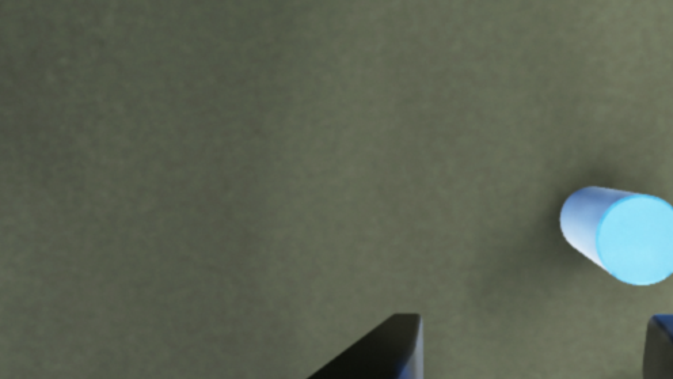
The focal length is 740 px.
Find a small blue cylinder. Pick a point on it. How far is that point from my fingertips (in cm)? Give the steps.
Where the fingertips would meet: pixel (532, 348), depth ≈ 11.0 cm
Small blue cylinder: pixel (651, 249), depth ≈ 13.2 cm
Forward = object depth − fingertip depth = 13.2 − 11.0 = 2.2 cm
Right of the fingertips ≈ 2.4 cm
Down from the fingertips ≈ -1.5 cm
Total distance = √(forward² + right² + down²) = √(2.2² + 2.4² + (-1.5)²) = 3.6 cm
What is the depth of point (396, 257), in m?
0.184
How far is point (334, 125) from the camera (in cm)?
18.0
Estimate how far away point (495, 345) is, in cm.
18.7
